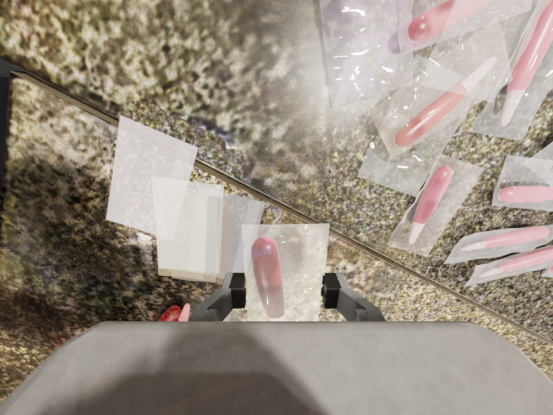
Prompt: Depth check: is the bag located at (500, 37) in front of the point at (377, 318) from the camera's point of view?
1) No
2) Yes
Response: 1)

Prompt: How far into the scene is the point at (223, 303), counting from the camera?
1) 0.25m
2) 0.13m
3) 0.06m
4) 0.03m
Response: 2)

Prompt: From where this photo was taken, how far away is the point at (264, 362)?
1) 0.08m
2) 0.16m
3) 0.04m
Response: 1)

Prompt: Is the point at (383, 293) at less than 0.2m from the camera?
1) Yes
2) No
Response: 2)

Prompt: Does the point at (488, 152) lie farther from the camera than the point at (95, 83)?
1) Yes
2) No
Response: 1)

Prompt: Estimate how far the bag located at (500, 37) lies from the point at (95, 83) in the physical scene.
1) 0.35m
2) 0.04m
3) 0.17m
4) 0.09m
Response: 1)

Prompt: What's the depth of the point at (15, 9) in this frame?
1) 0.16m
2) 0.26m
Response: 1)

